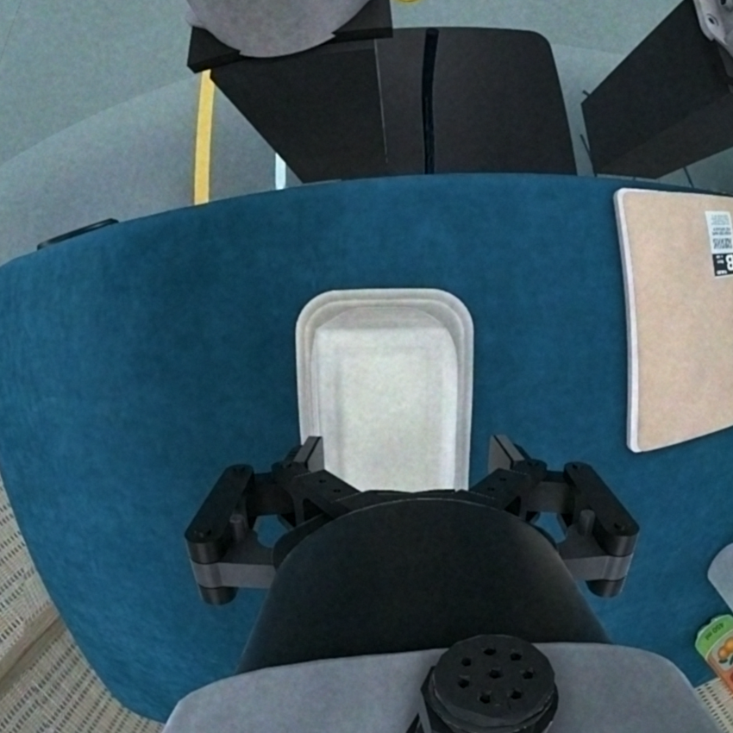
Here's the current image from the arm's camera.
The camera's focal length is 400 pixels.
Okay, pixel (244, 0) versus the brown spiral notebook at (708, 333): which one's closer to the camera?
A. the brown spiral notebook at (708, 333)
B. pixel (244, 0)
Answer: B.
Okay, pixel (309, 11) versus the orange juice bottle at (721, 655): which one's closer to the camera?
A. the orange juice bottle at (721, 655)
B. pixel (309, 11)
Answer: B.
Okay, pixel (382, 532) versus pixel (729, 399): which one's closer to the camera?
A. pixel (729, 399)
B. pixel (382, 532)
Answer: B.
